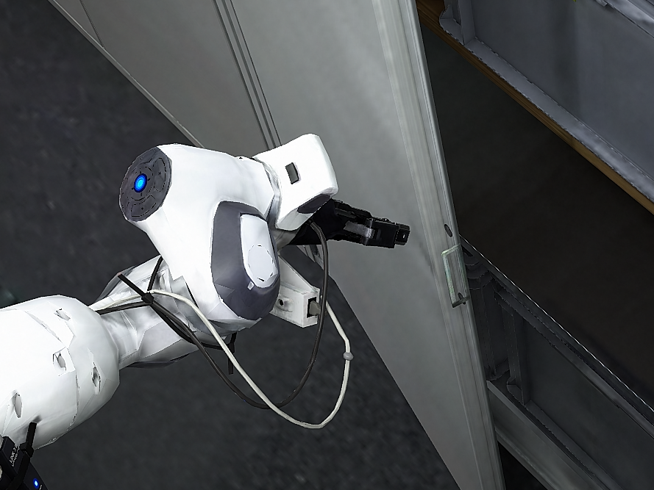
What distance separates pixel 438,479 from the camera?
[A] 7.2 meters [B] 1.5 meters [C] 4.3 meters [D] 2.6 meters
[D] 2.6 meters
What's the z-distance of pixel 126,236 from the camera?
[A] 2.9 meters [B] 5.8 meters [C] 2.0 meters [D] 4.1 meters
[A] 2.9 meters
Could you estimate how far pixel 32,135 is from the camera?
[A] 1.8 meters [B] 3.0 meters
[B] 3.0 meters
How far off is pixel 216,463 from whoever took this picture?
[A] 2.6 meters [B] 1.6 meters
[A] 2.6 meters
Work out how much farther pixel 444,67 lies from the camera than pixel 508,57 does.
[A] 0.7 meters [B] 0.4 meters
[A] 0.7 meters
At what distance from the camera does pixel 124,106 appear?
[A] 27.3 meters [B] 3.0 meters [C] 13.1 meters [D] 6.3 meters
[B] 3.0 meters
How far is pixel 508,57 from pixel 32,135?
[A] 2.6 meters [B] 1.6 meters
[B] 1.6 meters
